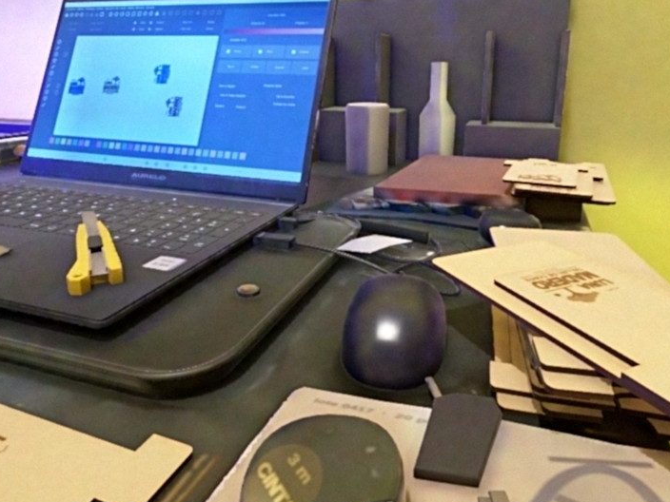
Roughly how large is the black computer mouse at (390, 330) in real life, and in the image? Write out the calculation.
Physical size ≈ 5.5 cm
Endpoints: (342, 328), (446, 333)
Size in the image = √((446 - 342)² + (333 - 328)²) = 104 px
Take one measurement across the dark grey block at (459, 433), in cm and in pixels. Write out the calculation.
Physical size ≈ 2.7 cm
Endpoints: (425, 428), (495, 439)
Size in the image = √((495 - 425)² + (439 - 428)²) = 71 px
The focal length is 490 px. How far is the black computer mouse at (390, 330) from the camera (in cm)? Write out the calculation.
Depth = focal length × physical size / size in the image = 490 × 5.5 / 104 = 25.9 cm
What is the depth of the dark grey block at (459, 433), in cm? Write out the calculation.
Depth = focal length × physical size / size in the image = 490 × 2.7 / 71 = 18.6 cm
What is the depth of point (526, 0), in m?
0.714
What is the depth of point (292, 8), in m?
0.514
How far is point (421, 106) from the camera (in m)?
0.797
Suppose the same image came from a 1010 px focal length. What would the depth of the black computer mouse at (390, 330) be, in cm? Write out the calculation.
Depth = focal length × physical size / size in the image = 1010 × 5.5 / 104 = 53.4 cm
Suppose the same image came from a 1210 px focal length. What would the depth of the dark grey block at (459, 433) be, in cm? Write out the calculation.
Depth = focal length × physical size / size in the image = 1210 × 2.7 / 71 = 46.0 cm
